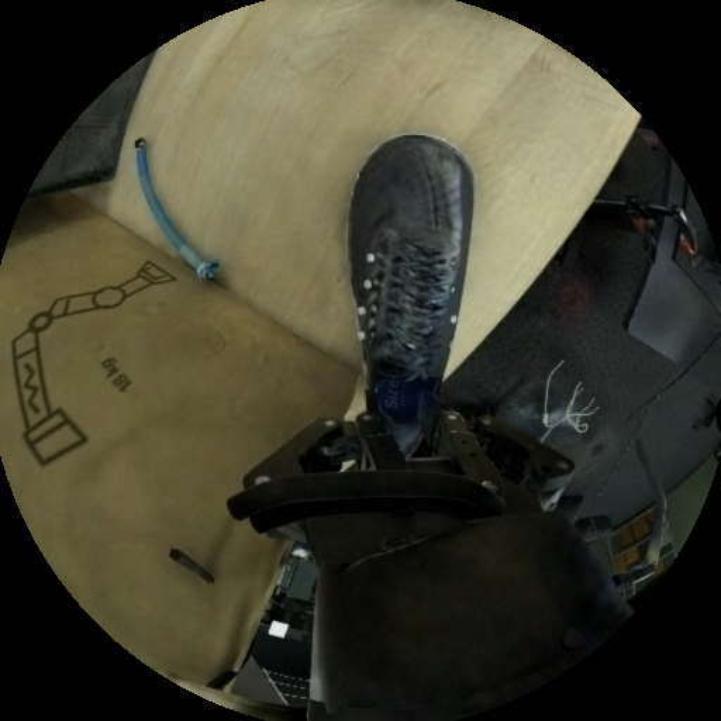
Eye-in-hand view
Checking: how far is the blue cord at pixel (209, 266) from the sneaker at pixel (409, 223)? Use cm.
Around 18.1 centimetres.
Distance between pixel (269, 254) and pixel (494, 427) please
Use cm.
Around 21.3 centimetres.
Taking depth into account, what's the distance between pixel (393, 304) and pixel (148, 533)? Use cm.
Around 17.2 centimetres.
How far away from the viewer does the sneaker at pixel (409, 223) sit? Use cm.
Around 12.7 centimetres.
